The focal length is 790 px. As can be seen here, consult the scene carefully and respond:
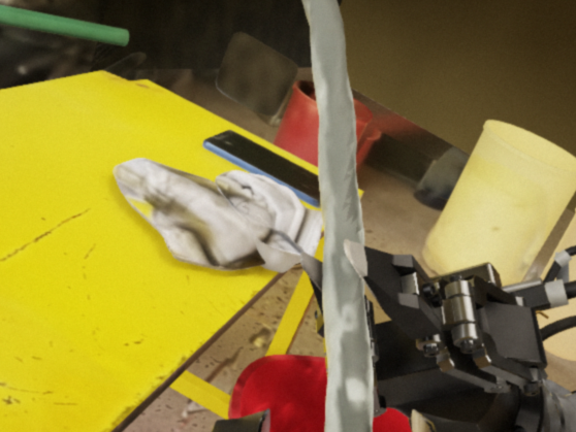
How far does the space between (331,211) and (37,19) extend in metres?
1.126

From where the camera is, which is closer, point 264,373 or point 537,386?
point 537,386

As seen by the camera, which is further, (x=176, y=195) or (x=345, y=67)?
(x=176, y=195)

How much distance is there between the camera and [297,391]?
1088 millimetres

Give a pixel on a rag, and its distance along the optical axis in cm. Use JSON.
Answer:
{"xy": [179, 208], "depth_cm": 69.3}

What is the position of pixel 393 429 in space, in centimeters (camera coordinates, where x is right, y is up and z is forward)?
(14.9, -30.1, 109.8)

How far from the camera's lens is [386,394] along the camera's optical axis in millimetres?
325

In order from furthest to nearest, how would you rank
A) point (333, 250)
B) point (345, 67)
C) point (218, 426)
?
point (345, 67), point (333, 250), point (218, 426)

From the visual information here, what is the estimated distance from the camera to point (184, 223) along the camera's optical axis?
2.227ft

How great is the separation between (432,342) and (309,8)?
0.457 feet

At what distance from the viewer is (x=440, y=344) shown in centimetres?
28.1

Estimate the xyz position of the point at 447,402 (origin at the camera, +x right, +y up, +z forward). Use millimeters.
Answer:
(68, -80, 334)

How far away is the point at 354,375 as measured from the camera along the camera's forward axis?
22.3 centimetres

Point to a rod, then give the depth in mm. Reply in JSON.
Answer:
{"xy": [345, 321], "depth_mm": 233}

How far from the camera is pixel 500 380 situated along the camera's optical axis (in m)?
0.303

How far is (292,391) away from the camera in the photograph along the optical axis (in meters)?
1.084

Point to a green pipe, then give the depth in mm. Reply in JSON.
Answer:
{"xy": [38, 24], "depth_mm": 1267}

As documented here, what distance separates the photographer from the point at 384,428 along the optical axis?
110.6 cm

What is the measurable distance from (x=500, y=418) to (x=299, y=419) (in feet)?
2.601

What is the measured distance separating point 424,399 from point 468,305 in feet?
0.229
